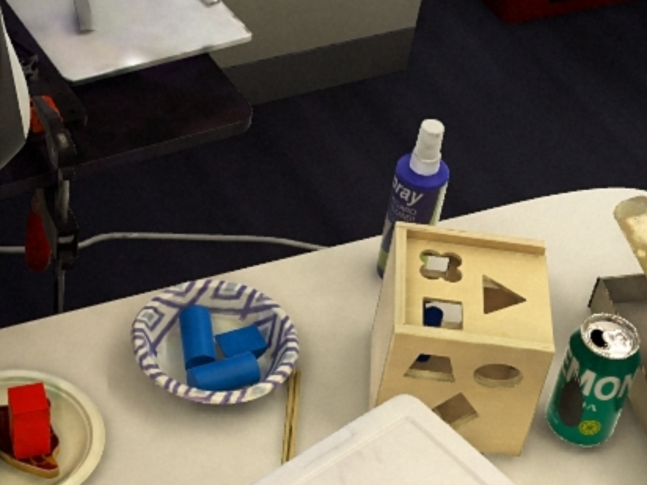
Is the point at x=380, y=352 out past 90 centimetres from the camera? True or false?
True.
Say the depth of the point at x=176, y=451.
About 138 centimetres.
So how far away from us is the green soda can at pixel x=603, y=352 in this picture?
About 136 centimetres.
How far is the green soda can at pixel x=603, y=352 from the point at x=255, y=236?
About 138 centimetres.
